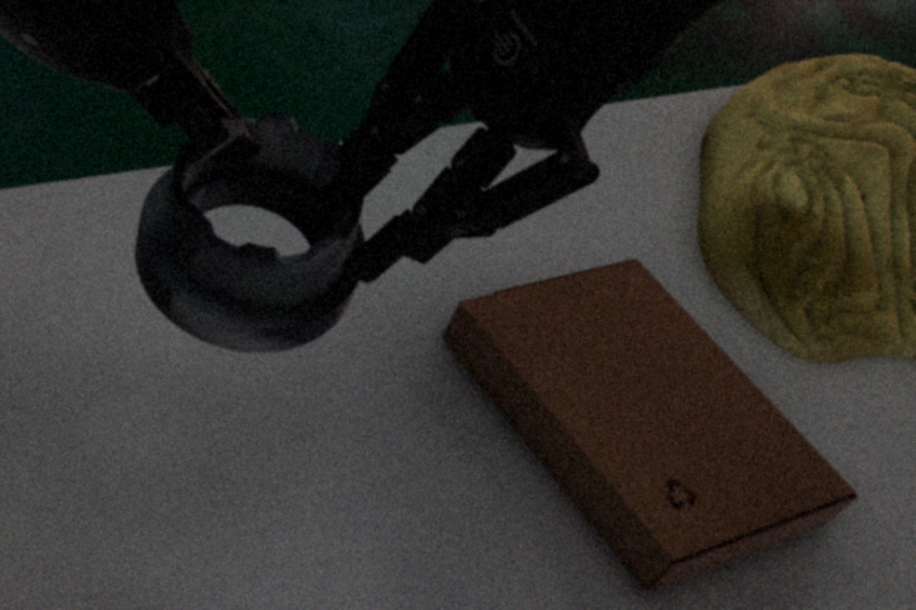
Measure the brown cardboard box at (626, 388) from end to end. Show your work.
Real span ~ 24.4 cm
Opposite edges: (540, 280), (757, 551)
Apparent span = sqrt((757 - 540)**2 + (551 - 280)**2) = 347 px
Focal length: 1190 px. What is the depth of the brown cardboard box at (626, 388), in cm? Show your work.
Depth = focal length * real span / apparent span = 1190 * 24.4 / 347 = 83.7 cm
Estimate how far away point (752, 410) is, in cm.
88.7
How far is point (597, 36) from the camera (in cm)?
48.0
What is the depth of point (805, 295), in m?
1.02
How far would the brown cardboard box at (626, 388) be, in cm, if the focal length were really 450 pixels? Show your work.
Depth = focal length * real span / apparent span = 450 * 24.4 / 347 = 31.6 cm
